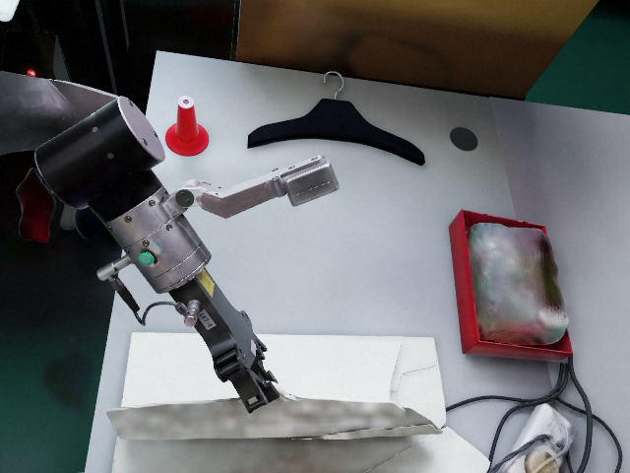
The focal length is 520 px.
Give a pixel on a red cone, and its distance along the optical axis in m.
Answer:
(185, 136), 0.798 m

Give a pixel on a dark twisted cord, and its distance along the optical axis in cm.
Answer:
(524, 447), 66.7 cm

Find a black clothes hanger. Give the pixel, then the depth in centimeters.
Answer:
(334,121), 88.7 centimeters

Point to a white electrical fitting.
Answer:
(559, 439)

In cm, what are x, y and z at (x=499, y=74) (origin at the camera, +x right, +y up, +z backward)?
(35.2, 30.9, -99.5)

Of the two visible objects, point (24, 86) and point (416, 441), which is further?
point (416, 441)

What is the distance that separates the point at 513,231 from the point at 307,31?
47.8cm

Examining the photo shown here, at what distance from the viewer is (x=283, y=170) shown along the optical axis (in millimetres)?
428

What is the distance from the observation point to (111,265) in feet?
1.45

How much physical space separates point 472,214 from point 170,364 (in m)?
0.50

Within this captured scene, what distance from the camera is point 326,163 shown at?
1.357 feet

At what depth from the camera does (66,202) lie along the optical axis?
39.8cm

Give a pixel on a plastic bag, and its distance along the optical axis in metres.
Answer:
(513, 280), 0.745 metres

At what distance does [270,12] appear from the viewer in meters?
0.86

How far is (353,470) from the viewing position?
2.105 ft

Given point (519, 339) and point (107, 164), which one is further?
point (519, 339)

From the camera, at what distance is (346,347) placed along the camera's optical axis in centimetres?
70.6

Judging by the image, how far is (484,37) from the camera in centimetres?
91.7

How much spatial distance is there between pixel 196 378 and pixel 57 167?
342 millimetres

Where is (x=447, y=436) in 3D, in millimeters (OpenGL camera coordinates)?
(174, -262, -684)

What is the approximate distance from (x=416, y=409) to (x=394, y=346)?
0.284 feet

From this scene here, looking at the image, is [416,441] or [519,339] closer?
[416,441]
